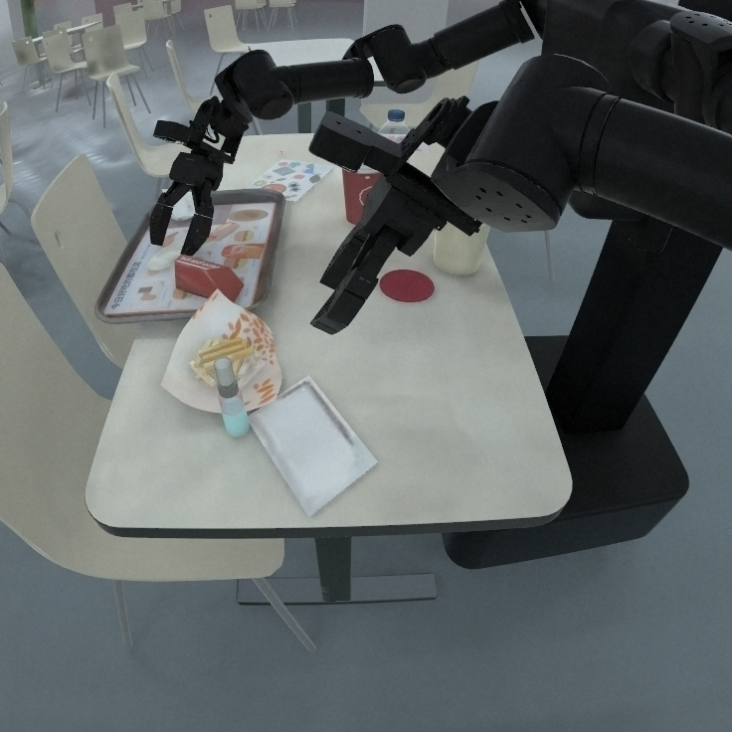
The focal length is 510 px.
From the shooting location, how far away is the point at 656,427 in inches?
46.69

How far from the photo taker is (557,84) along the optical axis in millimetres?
298

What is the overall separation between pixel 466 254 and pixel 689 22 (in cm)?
51.4

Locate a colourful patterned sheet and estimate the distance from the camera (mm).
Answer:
(297, 179), 1124 mm

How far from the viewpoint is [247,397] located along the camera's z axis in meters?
0.641

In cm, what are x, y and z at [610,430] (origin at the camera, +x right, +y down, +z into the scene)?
(60.7, 15.0, 117.0)

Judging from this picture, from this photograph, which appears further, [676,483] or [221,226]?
[676,483]

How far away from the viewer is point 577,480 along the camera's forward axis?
1065 mm

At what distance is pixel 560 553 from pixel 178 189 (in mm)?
1172

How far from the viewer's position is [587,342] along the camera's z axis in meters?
1.036

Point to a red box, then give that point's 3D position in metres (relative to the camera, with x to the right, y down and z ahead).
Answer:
(211, 273), at (-0.239, -0.147, 0.765)

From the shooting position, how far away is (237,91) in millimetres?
844

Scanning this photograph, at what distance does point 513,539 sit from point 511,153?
92.3 centimetres

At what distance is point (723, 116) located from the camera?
14.64 inches

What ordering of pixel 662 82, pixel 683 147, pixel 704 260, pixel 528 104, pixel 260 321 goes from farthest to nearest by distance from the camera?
pixel 704 260 → pixel 260 321 → pixel 662 82 → pixel 528 104 → pixel 683 147

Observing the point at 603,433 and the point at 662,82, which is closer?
the point at 662,82

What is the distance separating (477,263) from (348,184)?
280 mm

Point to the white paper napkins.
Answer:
[309, 440]

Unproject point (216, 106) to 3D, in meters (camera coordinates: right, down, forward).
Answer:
(-0.254, -0.444, 0.776)

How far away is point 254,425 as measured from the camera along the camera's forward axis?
2.022 ft
